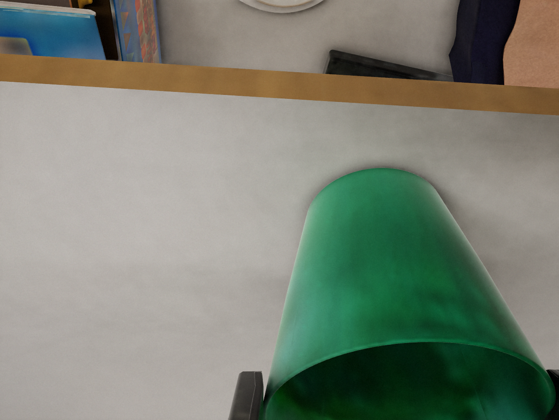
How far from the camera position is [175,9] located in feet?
2.23

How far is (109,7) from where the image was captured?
1.693 ft

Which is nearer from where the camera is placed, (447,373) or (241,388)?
(241,388)

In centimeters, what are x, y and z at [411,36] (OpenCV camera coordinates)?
(17.0, -22.4, 69.8)

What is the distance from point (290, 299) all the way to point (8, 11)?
1.408ft

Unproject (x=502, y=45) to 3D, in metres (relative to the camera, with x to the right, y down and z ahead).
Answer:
(0.252, -0.186, 0.614)

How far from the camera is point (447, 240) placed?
16.0 cm

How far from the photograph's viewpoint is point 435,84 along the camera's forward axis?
187mm

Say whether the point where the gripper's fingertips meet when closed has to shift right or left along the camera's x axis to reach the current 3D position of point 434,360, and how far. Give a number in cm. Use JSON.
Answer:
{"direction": "right", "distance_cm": 2.0}

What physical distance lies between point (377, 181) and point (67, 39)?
403 millimetres

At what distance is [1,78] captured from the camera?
173mm

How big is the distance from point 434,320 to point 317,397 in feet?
0.24

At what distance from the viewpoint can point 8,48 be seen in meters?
0.50

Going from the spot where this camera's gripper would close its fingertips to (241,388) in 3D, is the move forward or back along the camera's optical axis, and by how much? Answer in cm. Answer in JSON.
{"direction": "back", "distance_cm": 2.4}

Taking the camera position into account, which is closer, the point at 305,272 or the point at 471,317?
the point at 471,317

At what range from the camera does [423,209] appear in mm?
171

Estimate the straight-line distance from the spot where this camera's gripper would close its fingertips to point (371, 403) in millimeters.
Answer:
31

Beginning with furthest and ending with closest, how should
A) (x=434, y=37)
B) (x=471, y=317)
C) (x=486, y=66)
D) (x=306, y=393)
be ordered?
1. (x=434, y=37)
2. (x=486, y=66)
3. (x=306, y=393)
4. (x=471, y=317)

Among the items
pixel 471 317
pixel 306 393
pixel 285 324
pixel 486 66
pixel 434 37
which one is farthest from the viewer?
pixel 434 37

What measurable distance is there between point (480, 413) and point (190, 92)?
13.9 cm

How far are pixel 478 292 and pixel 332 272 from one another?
0.128 ft

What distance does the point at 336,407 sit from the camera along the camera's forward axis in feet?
0.62

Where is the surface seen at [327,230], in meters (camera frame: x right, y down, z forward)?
(0.015, 0.006, 0.172)

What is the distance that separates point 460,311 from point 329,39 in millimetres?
621

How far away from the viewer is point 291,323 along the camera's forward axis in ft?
0.50

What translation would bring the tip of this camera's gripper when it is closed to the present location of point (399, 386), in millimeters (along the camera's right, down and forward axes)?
(8, 10, 30)

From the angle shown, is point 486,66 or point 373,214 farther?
point 486,66
